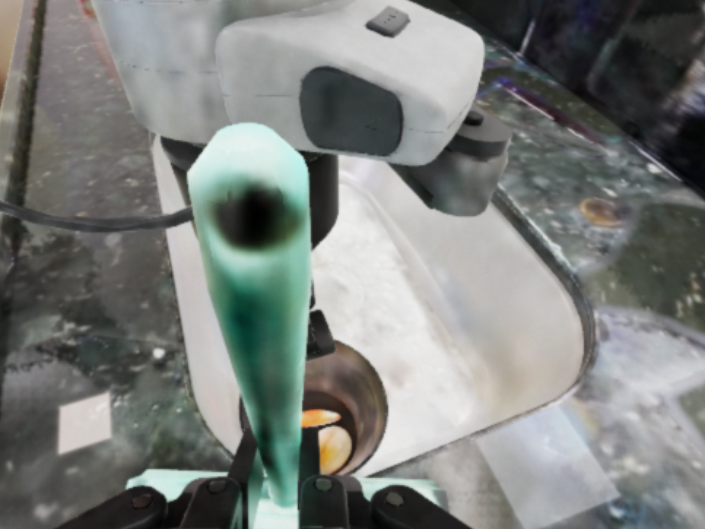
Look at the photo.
How far is the green squeegee located at <270, 285> from the point at <78, 475>? A rough figure will do.
Answer: ~9 in
How far is the point at <588, 453> from the point at <593, 160>? A rough figure will do.
Answer: ~11 in
How far is the point at <158, 317> from the point at <626, 423>? A rough figure will do.
Answer: ~12 in
